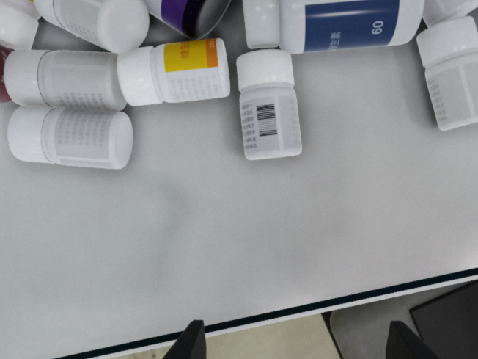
How far from the camera would you say the small white bottle @ (109, 20) is?
A: 7.6 inches
B: 12.6 inches
C: 4.6 inches
D: 2.8 inches
=> A
How about the white bottle @ (273, 117), does it exceed 2 inches across?
A: No
B: Yes
=> A
